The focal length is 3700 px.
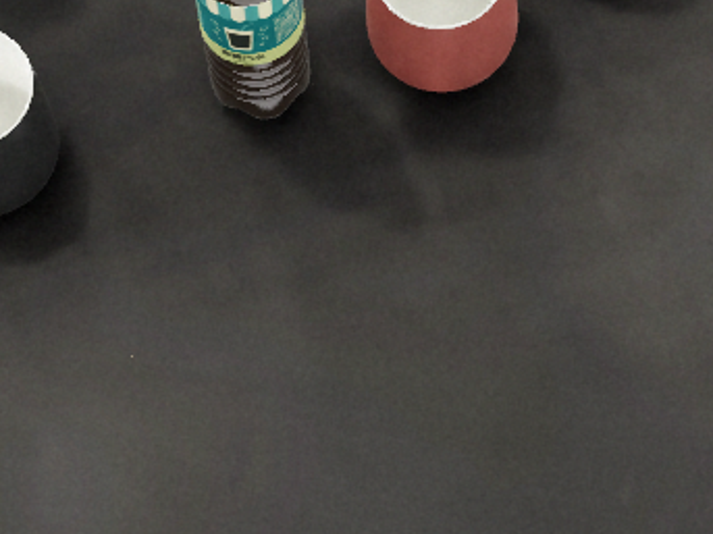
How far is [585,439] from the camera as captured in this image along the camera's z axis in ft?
7.080

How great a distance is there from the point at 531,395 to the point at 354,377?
0.105m

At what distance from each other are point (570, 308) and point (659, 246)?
0.220ft

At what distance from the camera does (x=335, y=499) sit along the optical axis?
215.0 centimetres

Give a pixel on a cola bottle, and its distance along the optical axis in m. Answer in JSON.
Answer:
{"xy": [269, 42], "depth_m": 2.149}

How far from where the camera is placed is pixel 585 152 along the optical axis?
87.86 inches

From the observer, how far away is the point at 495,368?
2.178 metres

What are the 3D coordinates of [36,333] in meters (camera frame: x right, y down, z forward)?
(-0.190, 0.040, 2.200)

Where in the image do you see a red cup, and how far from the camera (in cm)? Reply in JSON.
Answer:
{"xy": [445, 9], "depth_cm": 226.8}

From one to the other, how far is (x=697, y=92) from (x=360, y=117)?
20.5cm

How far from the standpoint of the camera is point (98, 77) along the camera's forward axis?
7.433 feet

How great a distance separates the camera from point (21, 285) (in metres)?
2.212

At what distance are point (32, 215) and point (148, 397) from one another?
0.140 m

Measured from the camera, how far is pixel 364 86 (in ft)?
7.401

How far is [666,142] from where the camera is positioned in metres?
2.232

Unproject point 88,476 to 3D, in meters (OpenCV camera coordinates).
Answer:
(-0.157, 0.123, 2.162)
